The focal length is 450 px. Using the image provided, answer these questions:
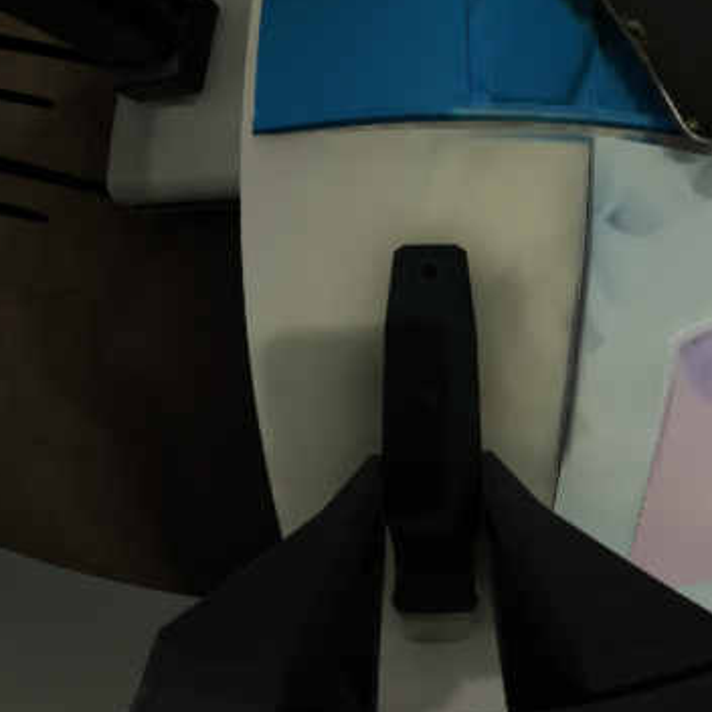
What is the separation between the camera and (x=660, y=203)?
0.09 metres

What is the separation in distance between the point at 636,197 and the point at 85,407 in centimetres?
116.4

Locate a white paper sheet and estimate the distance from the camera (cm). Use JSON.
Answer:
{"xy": [654, 209], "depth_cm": 9.1}

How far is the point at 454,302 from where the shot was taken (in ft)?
0.31

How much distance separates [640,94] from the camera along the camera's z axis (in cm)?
8.5

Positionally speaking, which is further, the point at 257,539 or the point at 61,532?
the point at 61,532

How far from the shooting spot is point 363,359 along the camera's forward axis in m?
0.11

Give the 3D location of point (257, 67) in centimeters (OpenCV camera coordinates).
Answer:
(-2.9, -7.3, 10.0)

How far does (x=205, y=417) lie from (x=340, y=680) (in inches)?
36.45

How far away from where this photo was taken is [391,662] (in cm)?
14.0

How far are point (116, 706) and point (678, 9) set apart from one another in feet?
3.97

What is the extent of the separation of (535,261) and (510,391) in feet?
0.11

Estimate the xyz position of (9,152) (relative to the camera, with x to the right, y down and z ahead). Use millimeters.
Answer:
(-943, -501, 877)

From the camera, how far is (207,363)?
0.90 meters

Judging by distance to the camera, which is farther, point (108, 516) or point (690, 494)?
point (108, 516)

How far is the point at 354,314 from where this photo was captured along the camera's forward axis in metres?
0.11

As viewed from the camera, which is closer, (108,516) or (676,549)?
(676,549)

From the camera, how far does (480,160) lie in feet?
0.32
